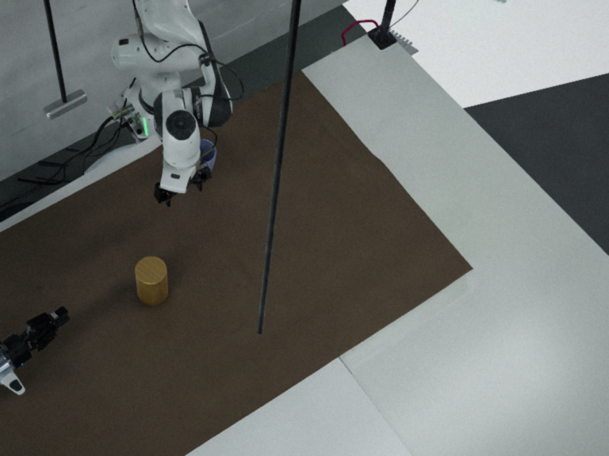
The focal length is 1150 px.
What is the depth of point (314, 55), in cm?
439.8
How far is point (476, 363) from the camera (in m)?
3.040
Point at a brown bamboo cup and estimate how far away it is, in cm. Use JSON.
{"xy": [157, 289], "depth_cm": 295.8}
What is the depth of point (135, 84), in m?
3.388
